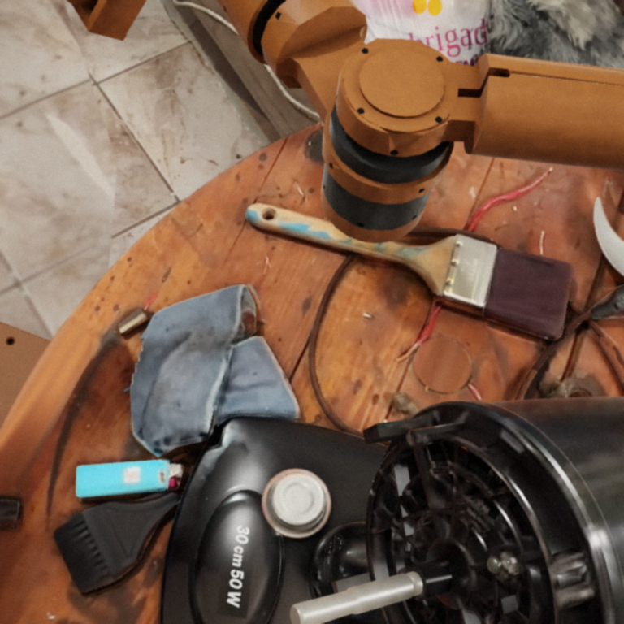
Query: need distance the brown power cord at column 599, row 310 to the wooden paint brush at column 528, row 287
a) 19 centimetres b) 7 centimetres c) 11 centimetres d) 32 centimetres
Result: b) 7 centimetres
Query: need distance the point at column 367, row 541 to the silver fan blade at column 615, row 254
a) 33 centimetres b) 23 centimetres c) 49 centimetres d) 71 centimetres
Result: c) 49 centimetres
Query: need distance the black small brush at column 98, row 563 to the grey cap at column 289, row 502
a) 23 centimetres b) 36 centimetres c) 14 centimetres d) 57 centimetres
Result: c) 14 centimetres
Query: need distance the blue cloth at column 175, row 390 to the light blue lighter at column 88, row 483
a) 15 centimetres b) 25 centimetres c) 9 centimetres
Result: c) 9 centimetres
Query: need distance the point at column 167, row 383 to the point at column 179, row 383
Report lengths in cm.
Result: 1 centimetre
Query: need distance the point at column 266, row 496 to the point at column 617, row 439
a) 15 centimetres b) 32 centimetres
Result: b) 32 centimetres
Query: Give me the depth of the silver fan blade at column 615, row 254.
a) 68 centimetres b) 123 centimetres
Result: a) 68 centimetres
Query: Tell me the distance between the point at column 403, row 183 and the point at column 579, row 157.
a) 4 centimetres b) 9 centimetres
Result: b) 9 centimetres
